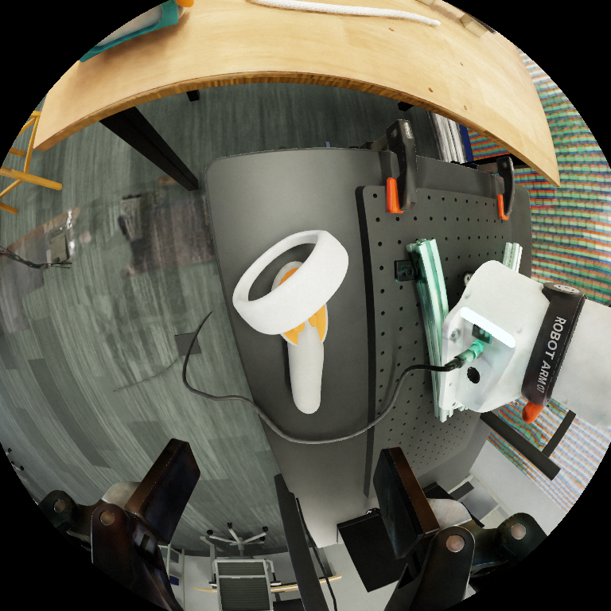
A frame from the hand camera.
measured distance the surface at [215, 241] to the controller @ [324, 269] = 118 millimetres
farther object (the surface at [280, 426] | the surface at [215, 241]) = the surface at [280, 426]
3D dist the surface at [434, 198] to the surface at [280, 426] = 347 millimetres
